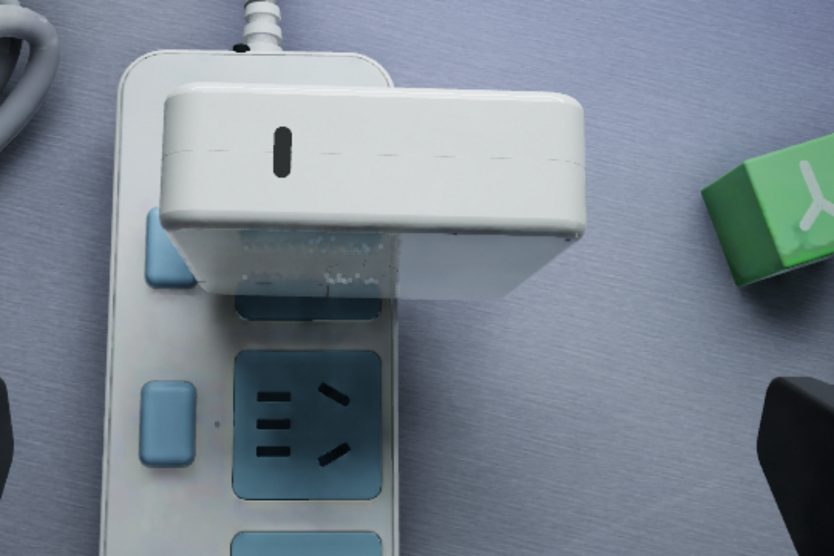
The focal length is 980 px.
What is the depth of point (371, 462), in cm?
22.9
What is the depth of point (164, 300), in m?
0.233
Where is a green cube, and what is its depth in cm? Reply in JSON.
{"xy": [772, 216], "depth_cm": 24.4}
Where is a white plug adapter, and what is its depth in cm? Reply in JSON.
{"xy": [494, 196], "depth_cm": 16.2}
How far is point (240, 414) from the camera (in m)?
0.230
